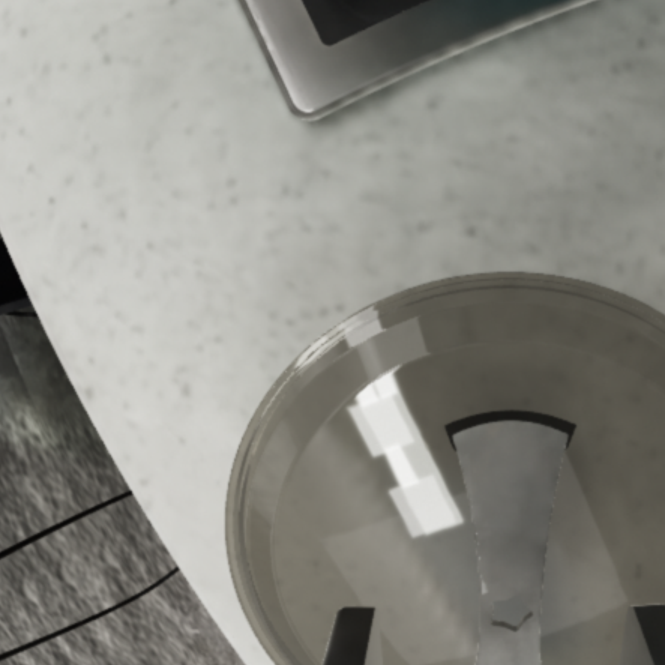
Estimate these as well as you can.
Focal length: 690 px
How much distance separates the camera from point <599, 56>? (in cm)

10.7 centimeters.

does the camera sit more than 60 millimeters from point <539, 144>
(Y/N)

Y.

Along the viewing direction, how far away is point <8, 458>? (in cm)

121.4 centimeters.

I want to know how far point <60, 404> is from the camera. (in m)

1.164 meters.

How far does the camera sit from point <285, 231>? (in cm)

12.4 centimeters.

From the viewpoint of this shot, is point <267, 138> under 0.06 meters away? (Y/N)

N.

